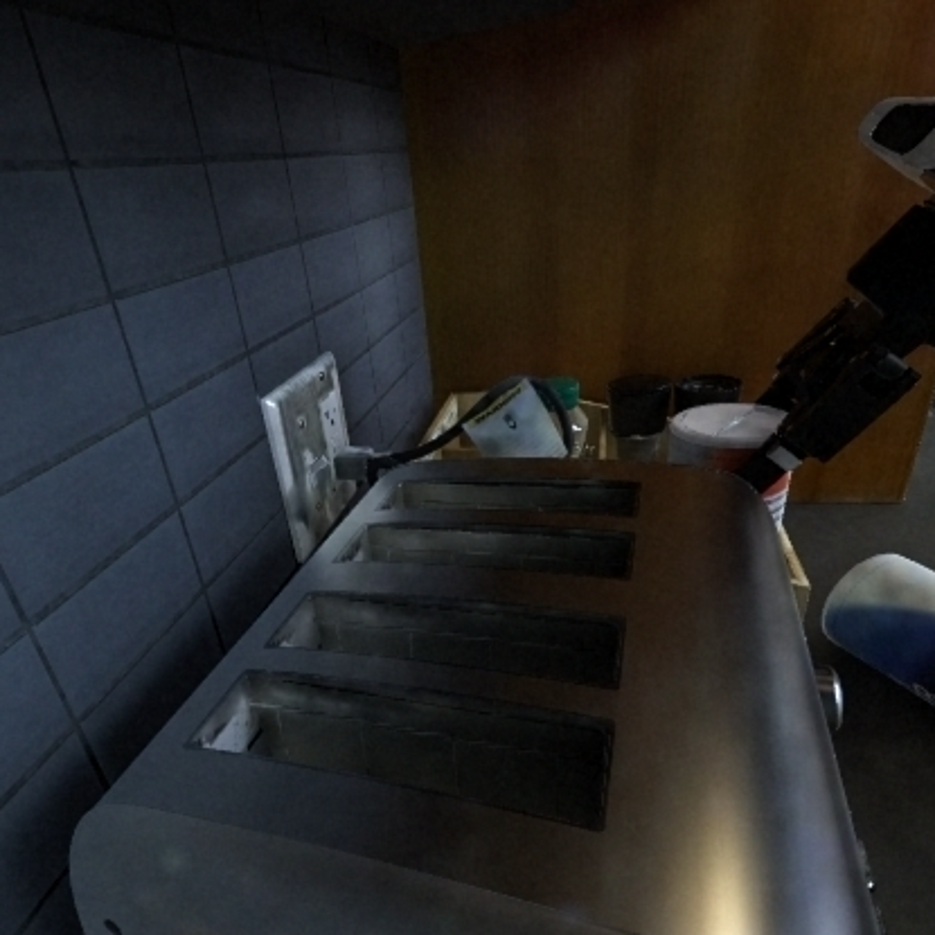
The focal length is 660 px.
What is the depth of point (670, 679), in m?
0.213
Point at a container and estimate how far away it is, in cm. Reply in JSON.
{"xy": [636, 399], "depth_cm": 62.7}
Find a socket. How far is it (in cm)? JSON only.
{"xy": [307, 431], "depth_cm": 43.4}
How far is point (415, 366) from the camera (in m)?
0.698
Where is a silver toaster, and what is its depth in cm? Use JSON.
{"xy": [433, 848], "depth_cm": 16.9}
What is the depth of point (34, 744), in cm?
24.1
